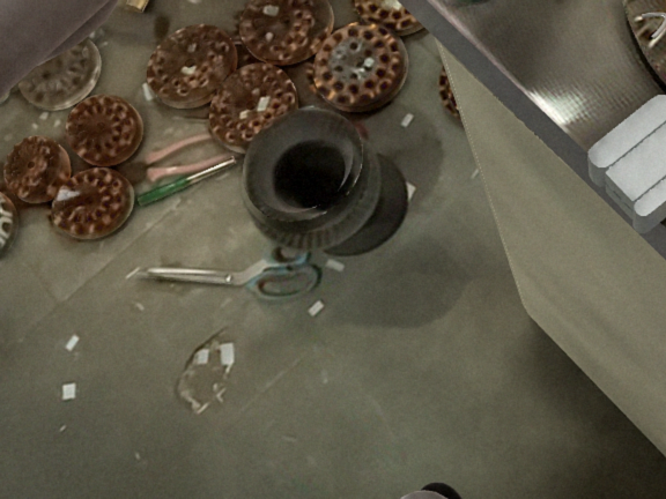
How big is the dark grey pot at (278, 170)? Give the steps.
True size ~ 16.1 cm
Edge pixels: (249, 199), (354, 129)
Size in pixels = sqrt((354 - 249)**2 + (199 - 129)**2) = 126 px
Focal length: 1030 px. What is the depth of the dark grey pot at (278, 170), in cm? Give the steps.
Depth = focal length * true size / size in pixels = 1030 * 16.1 / 126 = 131.6 cm
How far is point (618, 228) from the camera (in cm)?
56.9
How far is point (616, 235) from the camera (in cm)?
58.2
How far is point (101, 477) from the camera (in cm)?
128.1
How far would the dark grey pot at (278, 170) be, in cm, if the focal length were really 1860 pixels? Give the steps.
Depth = focal length * true size / size in pixels = 1860 * 16.1 / 126 = 237.7 cm
